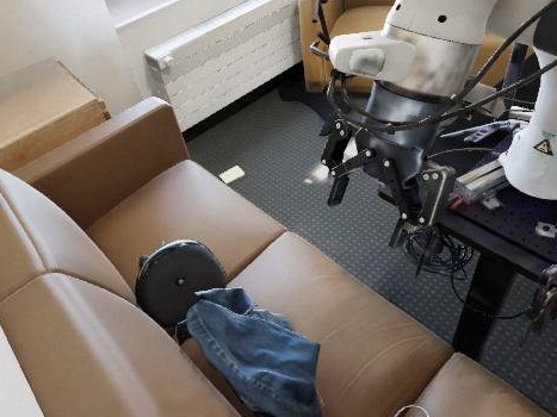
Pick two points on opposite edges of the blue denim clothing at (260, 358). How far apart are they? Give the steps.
Physical size ≈ 33.9 cm
Endpoints: (194, 305), (320, 406)
Size in pixels = √((320 − 194)² + (406 − 305)²) = 161 px
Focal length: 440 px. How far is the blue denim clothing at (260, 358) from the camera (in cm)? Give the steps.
Depth = focal length × physical size / size in pixels = 440 × 33.9 / 161 = 92.6 cm
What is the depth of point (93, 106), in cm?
163.9
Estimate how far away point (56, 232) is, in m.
1.07
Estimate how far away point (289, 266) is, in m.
1.28
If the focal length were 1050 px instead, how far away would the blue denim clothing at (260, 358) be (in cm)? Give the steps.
Depth = focal length × physical size / size in pixels = 1050 × 33.9 / 161 = 221.1 cm
